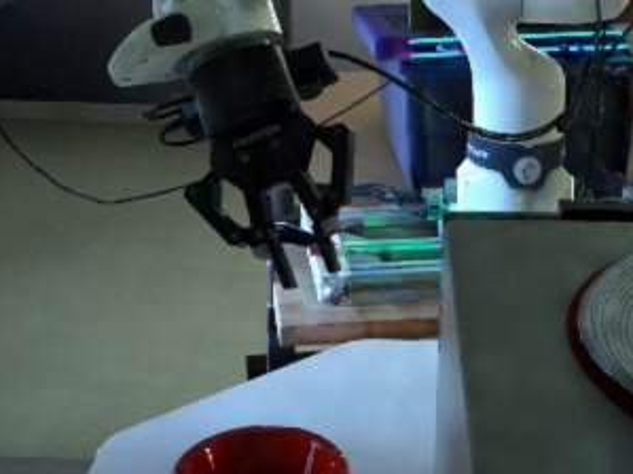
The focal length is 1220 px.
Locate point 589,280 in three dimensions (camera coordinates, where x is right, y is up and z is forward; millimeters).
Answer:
(174, -28, 769)

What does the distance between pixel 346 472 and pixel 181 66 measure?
373mm

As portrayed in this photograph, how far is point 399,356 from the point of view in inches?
52.84

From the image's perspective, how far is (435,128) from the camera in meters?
1.748

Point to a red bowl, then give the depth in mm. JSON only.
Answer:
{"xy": [312, 458], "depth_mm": 1086}

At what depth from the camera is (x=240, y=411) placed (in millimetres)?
1236

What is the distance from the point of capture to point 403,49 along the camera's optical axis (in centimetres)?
172.4

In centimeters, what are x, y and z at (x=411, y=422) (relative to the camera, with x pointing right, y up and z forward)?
(9.5, -18.4, 121.0)

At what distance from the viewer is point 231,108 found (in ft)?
2.910

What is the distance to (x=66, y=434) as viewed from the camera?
262.5 cm

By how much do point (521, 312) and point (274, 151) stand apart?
25.3 cm

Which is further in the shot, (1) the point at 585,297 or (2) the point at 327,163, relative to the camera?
(2) the point at 327,163

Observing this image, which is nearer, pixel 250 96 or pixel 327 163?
pixel 250 96

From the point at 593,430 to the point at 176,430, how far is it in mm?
671

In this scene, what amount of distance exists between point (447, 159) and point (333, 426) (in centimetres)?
66.3

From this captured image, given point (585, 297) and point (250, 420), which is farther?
point (250, 420)

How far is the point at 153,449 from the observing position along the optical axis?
1.172 m

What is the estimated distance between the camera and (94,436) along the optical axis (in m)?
2.615
